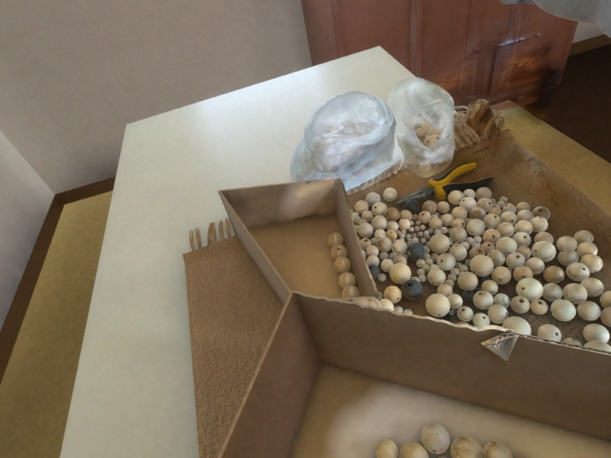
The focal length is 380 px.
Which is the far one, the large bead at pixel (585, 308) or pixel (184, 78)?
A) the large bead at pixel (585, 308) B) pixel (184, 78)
B

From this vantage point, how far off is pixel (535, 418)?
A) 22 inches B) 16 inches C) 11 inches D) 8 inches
B

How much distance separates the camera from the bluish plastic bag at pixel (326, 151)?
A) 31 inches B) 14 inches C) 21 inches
C

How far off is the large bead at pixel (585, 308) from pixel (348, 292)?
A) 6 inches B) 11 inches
B

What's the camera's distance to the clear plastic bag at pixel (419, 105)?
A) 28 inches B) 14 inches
A

